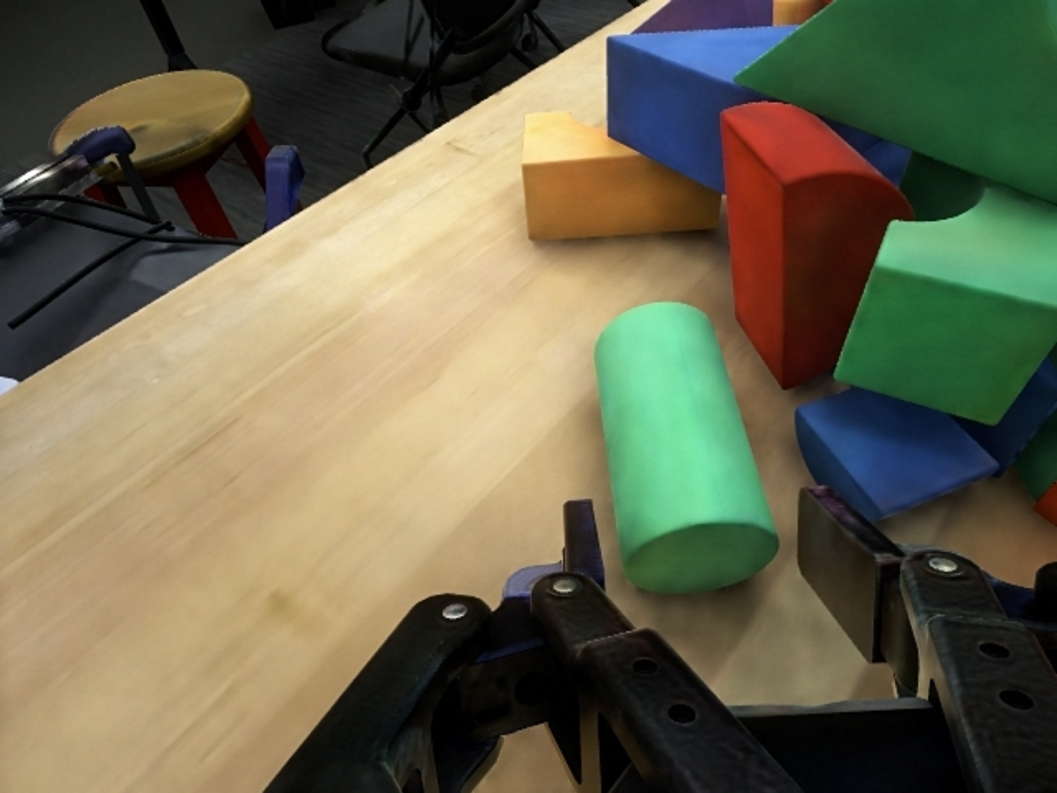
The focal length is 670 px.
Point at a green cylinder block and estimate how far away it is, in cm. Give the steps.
Position in the image: (669, 377)
Edges: (627, 310), (711, 589)
Apparent size = √((711 - 627)² + (589 - 310)²) = 291 px
Physical size ≈ 7.9 cm
Depth = focal length · physical size / apparent size = 670 · 7.9 / 291 = 18.2 cm
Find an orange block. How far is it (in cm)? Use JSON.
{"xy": [585, 200], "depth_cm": 26.0}
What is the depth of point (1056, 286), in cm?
13.2
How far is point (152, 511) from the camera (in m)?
0.20
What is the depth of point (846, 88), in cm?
16.9
